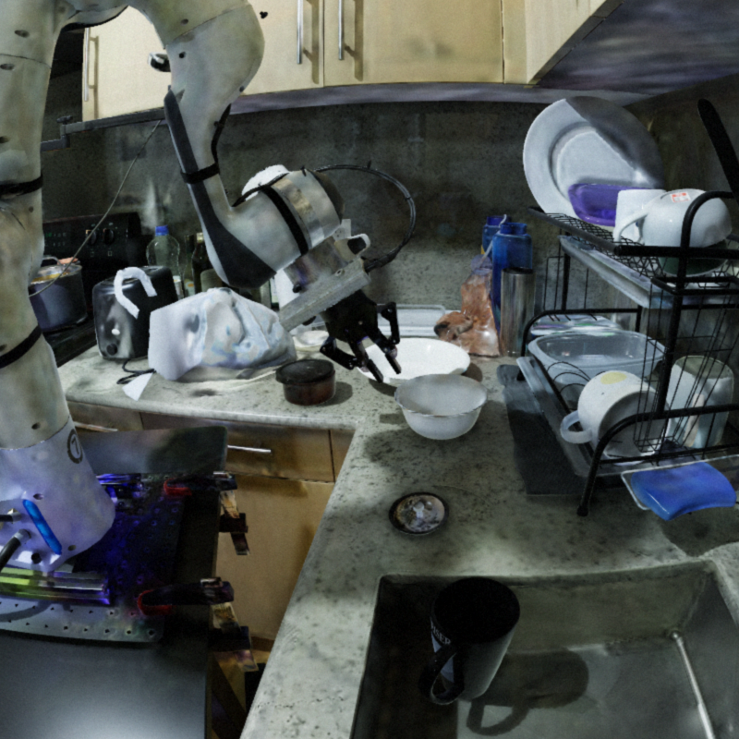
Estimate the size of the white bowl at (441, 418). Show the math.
Actual size: about 12.1 cm
Edge pixels: (400, 406), (481, 406)
Apparent size = 481 - 400 = 81 px
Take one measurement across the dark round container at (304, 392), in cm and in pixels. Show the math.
Actual size: about 9.3 cm
Edge pixels: (285, 398), (335, 384)
Apparent size = sqrt((335 - 285)^2 + (398 - 384)^2) = 52 px
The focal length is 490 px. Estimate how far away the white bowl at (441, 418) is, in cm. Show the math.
Depth = focal length * actual size / apparent size = 490 * 12.1 / 81 = 73.2 cm
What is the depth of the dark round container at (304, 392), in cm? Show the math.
Depth = focal length * actual size / apparent size = 490 * 9.3 / 52 = 87.6 cm
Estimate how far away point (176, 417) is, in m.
0.878
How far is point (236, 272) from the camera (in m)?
0.537
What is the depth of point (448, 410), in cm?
81.0
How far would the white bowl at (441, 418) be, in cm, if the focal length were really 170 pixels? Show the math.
Depth = focal length * actual size / apparent size = 170 * 12.1 / 81 = 25.4 cm
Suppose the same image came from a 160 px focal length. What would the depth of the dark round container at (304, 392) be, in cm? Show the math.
Depth = focal length * actual size / apparent size = 160 * 9.3 / 52 = 28.6 cm
